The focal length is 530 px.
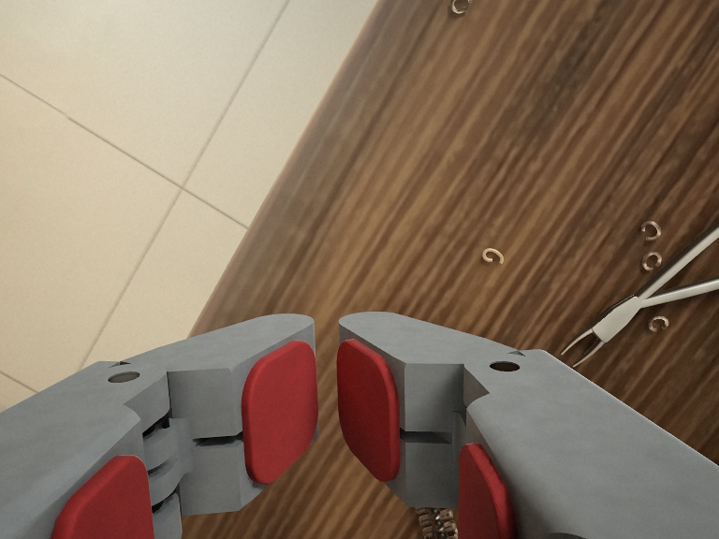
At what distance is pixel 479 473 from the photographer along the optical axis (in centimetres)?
7.4

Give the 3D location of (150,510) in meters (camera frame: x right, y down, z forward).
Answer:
(-0.034, 0.040, 0.087)

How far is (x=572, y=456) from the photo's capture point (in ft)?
0.23

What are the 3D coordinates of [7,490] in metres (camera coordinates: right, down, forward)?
(-0.045, 0.028, 0.067)

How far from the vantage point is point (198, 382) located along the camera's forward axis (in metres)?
0.11

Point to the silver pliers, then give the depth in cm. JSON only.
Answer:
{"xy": [606, 327], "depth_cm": 18.6}

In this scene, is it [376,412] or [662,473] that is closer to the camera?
[662,473]

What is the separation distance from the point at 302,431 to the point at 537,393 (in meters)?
0.07

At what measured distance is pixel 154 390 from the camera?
10.2 centimetres

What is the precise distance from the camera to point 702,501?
6.1 cm

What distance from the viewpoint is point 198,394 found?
113 mm

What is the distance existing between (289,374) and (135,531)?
5.4cm

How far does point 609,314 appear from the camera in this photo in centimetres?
18.5

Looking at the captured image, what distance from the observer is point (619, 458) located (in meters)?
0.07

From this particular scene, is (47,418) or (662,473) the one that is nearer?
(662,473)

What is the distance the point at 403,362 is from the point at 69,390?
6.6 cm
